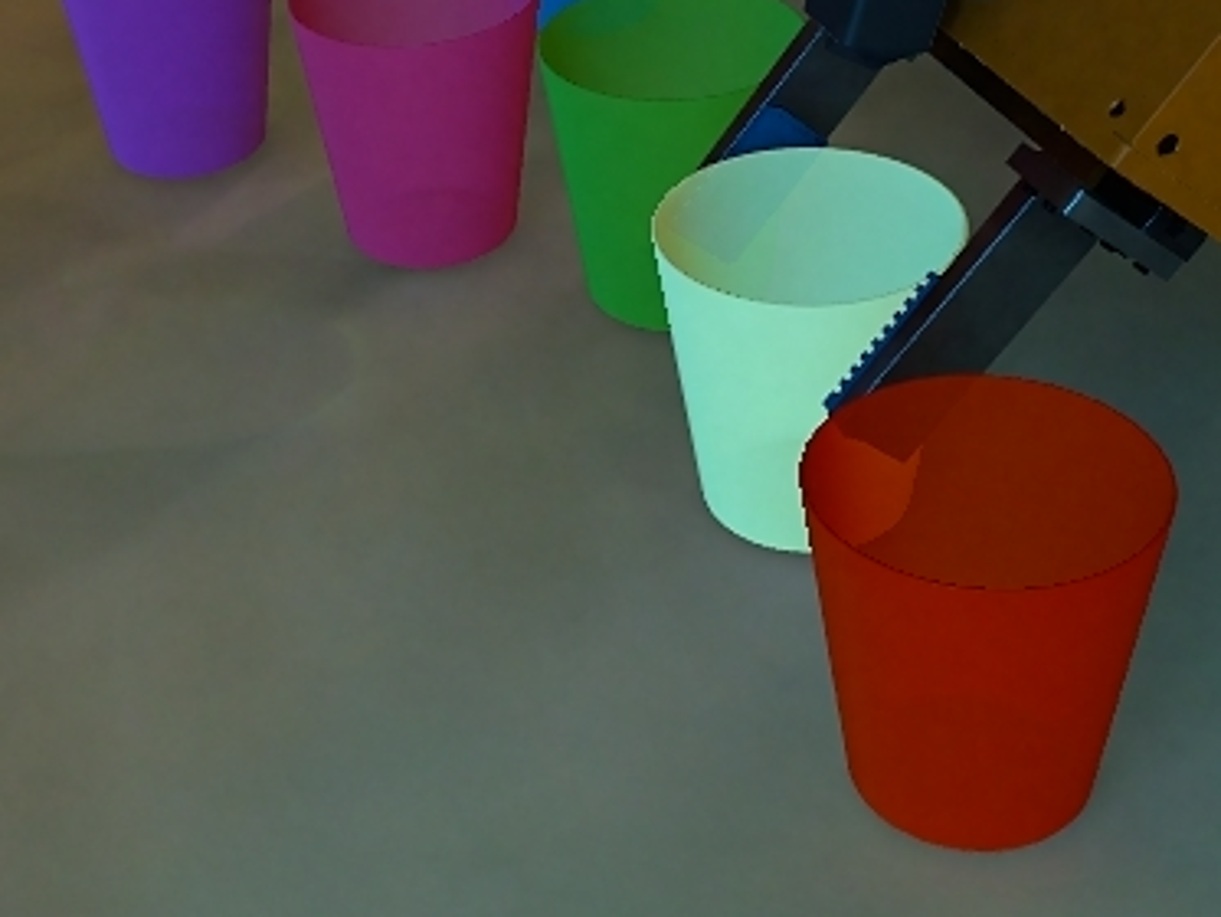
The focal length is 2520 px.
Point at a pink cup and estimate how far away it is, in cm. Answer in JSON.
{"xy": [423, 168], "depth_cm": 75.1}
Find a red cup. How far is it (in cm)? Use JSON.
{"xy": [993, 483], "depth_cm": 56.8}
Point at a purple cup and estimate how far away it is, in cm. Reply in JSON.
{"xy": [201, 96], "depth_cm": 82.0}
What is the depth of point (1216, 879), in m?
0.536
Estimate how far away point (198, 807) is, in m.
0.586
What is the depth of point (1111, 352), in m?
0.704
